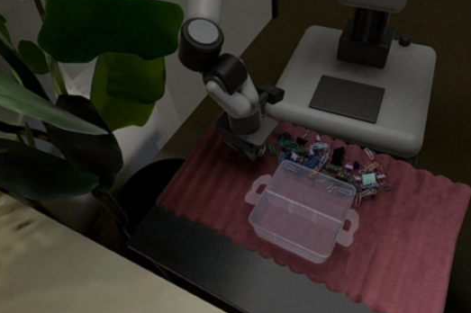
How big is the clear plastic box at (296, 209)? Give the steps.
Real span ≈ 19.6 cm
Endpoints: (248, 190), (356, 233)
Apparent span = √((356 - 248)² + (233 - 190)²) = 116 px
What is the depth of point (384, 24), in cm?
100.6
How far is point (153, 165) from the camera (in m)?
0.988
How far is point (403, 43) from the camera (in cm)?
116.5
